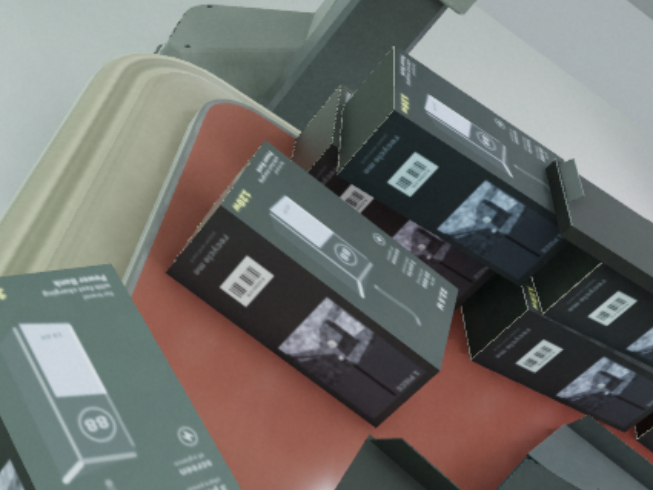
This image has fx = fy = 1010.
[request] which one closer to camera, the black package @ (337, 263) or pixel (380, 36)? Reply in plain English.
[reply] Comparing the black package @ (337, 263) with pixel (380, 36), the nearer to the camera is the black package @ (337, 263).
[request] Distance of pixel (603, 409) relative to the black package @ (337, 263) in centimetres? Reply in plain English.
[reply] From the black package @ (337, 263) to pixel (603, 409) it is 33.2 cm.
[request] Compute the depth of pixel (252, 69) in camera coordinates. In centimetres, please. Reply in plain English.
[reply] The estimated depth of pixel (252, 69) from the camera is 177.3 cm.
